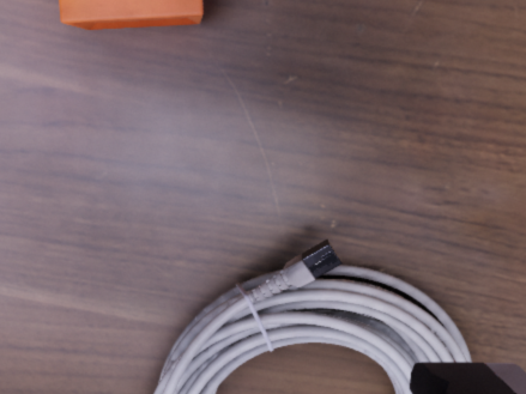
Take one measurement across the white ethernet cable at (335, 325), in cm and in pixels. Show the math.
True size ~ 13.1 cm
Opposite edges: (187, 325), (455, 325)
Apparent size = 455 - 187 = 268 px
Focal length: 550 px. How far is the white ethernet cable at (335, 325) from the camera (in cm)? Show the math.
Depth = focal length * true size / apparent size = 550 * 13.1 / 268 = 26.9 cm
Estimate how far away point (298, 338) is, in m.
0.256
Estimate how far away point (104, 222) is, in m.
0.268
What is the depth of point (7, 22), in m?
0.257
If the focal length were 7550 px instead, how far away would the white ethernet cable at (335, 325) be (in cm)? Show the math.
Depth = focal length * true size / apparent size = 7550 * 13.1 / 268 = 369.0 cm
